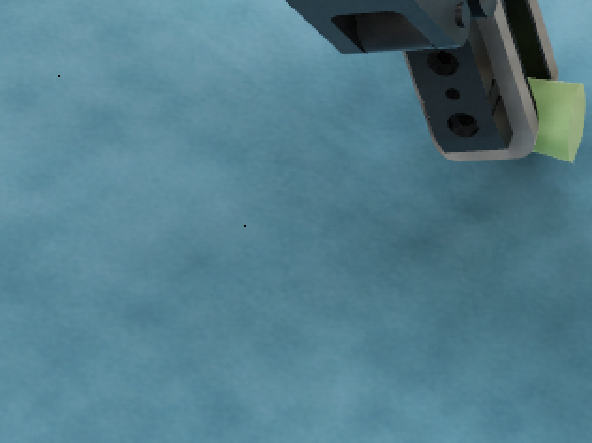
the depth at point (495, 329) (centimetres)? Just the number. -> 60.9
How far off is point (23, 400) from whoever took this picture (centimetres)? Just the number. -> 59.5
What is the distance between the camera and point (211, 295) (centimetres)? Just the number. -> 61.7
Point (228, 438) — depth (centimetres)? Just the number. -> 58.7
the depth at point (500, 115) (centimetres)? Just the number. -> 60.5
